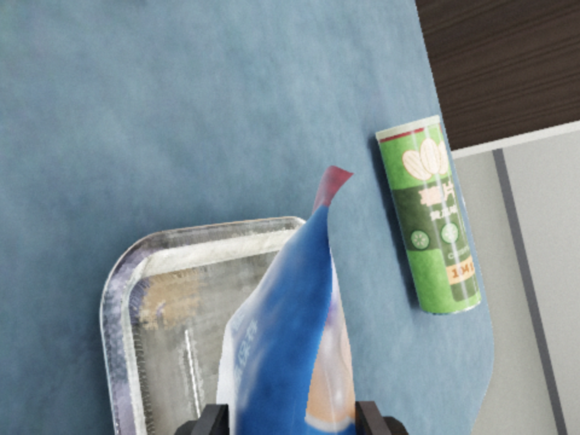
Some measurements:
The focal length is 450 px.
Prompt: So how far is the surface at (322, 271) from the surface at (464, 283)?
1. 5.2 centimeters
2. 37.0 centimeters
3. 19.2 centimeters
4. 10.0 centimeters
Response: 2

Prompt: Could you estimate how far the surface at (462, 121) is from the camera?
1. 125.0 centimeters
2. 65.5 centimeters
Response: 1

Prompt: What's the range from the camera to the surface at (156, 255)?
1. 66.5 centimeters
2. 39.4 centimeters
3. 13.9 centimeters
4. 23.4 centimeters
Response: 4

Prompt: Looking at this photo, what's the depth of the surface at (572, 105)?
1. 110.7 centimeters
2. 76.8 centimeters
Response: 1

